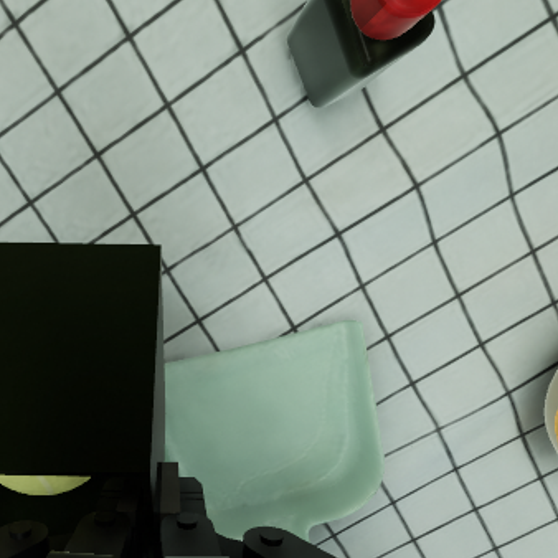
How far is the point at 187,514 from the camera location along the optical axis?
0.101m

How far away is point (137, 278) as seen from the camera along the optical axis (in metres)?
0.161

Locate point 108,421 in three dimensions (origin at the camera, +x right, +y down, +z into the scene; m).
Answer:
(-0.043, 0.035, 0.108)

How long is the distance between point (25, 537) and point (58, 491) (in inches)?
3.56

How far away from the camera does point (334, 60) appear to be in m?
0.243

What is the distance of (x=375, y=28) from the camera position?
21.7cm

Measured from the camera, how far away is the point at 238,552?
9.9cm

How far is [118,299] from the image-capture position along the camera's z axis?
149 millimetres

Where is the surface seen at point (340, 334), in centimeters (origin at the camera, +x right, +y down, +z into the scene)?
(3.2, 3.7, 31.6)

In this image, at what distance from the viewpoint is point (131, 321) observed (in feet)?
0.463

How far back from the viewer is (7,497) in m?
0.176
